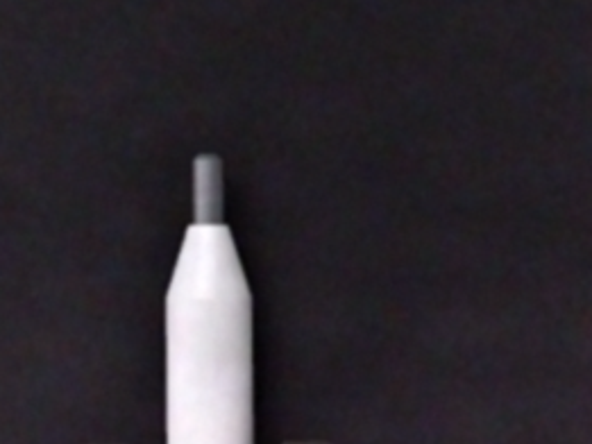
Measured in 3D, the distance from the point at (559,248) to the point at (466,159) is 2.0 cm.
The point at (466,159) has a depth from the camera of 20.9 cm.
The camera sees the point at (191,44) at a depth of 20.5 cm.
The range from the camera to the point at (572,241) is 21.1 cm.
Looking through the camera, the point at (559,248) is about 21.1 cm away.
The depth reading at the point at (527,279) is 21.0 cm.
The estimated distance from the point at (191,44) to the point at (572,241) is 6.9 cm.
